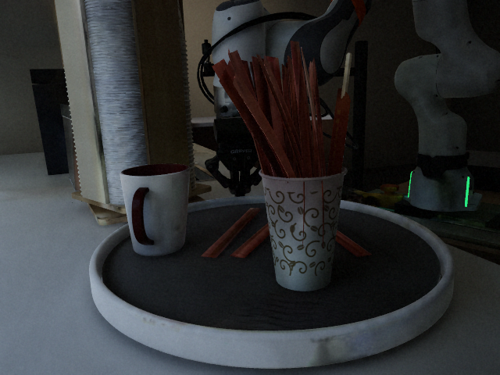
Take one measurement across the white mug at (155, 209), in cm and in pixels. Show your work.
True size ≈ 7.8 cm
Endpoints: (126, 214), (188, 205)
Size in pixels = √((188 − 126)² + (214 − 205)²) = 63 px
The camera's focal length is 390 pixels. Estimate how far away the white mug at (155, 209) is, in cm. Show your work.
Depth = focal length × true size ÷ size in pixels = 390 × 7.8 ÷ 63 = 48.3 cm
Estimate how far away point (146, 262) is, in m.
0.478
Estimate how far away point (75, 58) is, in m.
0.688
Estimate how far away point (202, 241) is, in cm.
54.2
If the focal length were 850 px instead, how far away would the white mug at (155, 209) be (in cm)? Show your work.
Depth = focal length × true size ÷ size in pixels = 850 × 7.8 ÷ 63 = 105.2 cm
